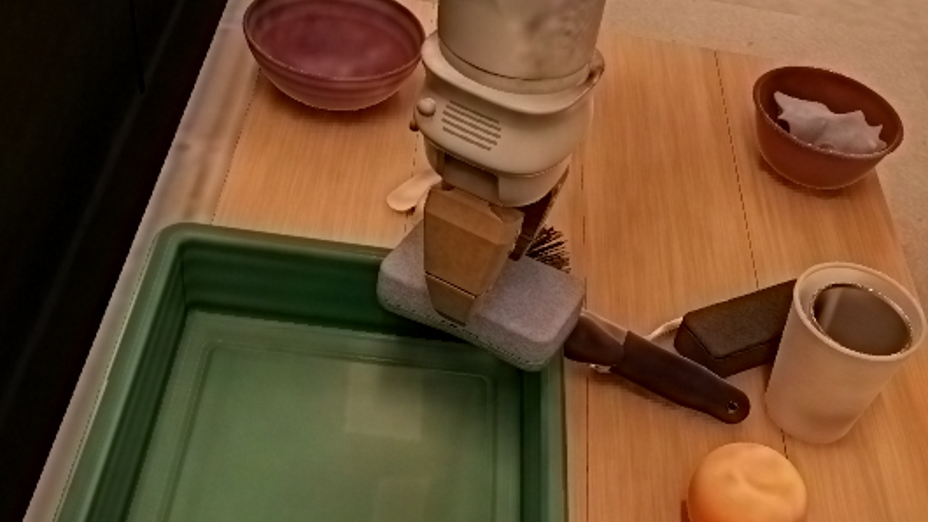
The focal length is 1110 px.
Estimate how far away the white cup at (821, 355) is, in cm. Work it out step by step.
Actual size ≈ 12.9 cm
Edges: (770, 416), (889, 277)
Size in the image = sqrt((889 - 770)^2 + (416 - 277)^2) = 183 px
Distance = focal length * actual size / size in the image = 1110 * 12.9 / 183 = 78.2 cm
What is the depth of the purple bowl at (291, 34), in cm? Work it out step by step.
Actual size ≈ 15.5 cm
Edges: (243, 18), (414, 71)
Size in the image = sqrt((414 - 243)^2 + (71 - 18)^2) = 179 px
Distance = focal length * actual size / size in the image = 1110 * 15.5 / 179 = 96.1 cm
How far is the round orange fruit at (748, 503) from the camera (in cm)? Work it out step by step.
Actual size ≈ 7.6 cm
Edges: (686, 503), (808, 503)
Size in the image = 808 - 686 = 122 px
Distance = focal length * actual size / size in the image = 1110 * 7.6 / 122 = 69.1 cm
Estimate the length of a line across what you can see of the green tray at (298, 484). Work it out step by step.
Actual size ≈ 27.0 cm
Edges: (70, 472), (568, 507)
Size in the image = sqrt((568 - 70)^2 + (507 - 472)^2) = 499 px
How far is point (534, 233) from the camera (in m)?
0.656
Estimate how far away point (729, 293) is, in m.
0.906
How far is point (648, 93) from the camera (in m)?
1.089
